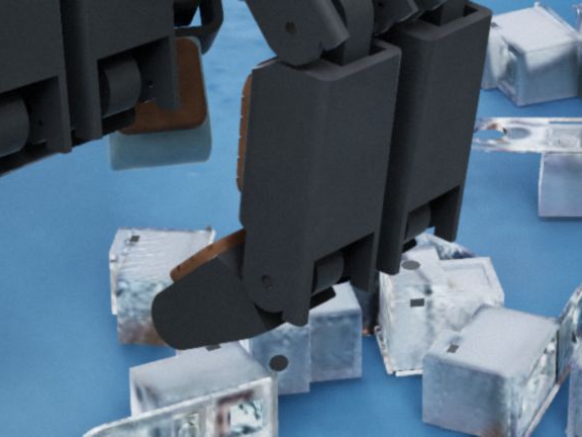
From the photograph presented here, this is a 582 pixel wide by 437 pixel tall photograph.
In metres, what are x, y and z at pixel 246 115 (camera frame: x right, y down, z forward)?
(-0.008, -0.017, 0.406)

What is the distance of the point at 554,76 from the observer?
0.635 meters

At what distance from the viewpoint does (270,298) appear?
16.27 inches

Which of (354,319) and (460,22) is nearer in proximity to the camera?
(460,22)

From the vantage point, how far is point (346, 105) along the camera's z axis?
0.397 m

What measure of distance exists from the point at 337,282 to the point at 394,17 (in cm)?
5.9

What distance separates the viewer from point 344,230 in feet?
1.348

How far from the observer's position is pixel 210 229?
541 mm

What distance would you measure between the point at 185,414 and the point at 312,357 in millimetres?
39

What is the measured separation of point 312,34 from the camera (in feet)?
1.276

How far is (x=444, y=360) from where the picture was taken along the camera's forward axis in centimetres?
49.2

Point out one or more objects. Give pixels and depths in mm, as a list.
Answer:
- loose clear housing (552, 70): 634 mm

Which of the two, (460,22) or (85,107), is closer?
(85,107)

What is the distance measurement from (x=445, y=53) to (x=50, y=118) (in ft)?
0.234

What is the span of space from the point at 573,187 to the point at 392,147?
0.161 m

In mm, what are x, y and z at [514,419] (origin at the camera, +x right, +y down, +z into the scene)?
(45, 40, 489)

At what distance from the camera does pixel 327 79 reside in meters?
0.391

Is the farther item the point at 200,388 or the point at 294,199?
the point at 200,388
